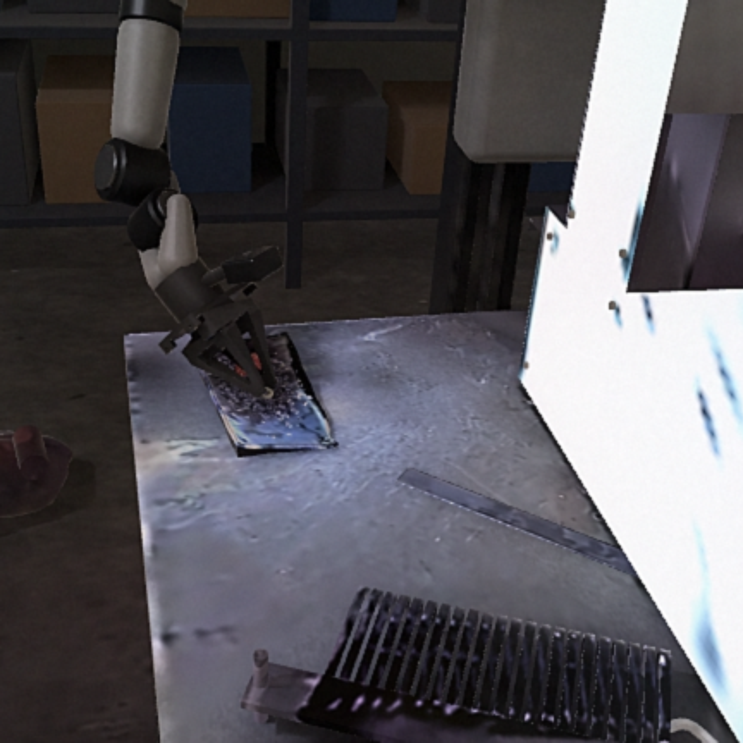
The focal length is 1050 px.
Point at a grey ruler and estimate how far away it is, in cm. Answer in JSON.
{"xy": [494, 508], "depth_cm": 92.8}
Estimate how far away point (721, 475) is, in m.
0.724
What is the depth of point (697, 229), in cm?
84.9
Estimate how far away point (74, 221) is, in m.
2.831
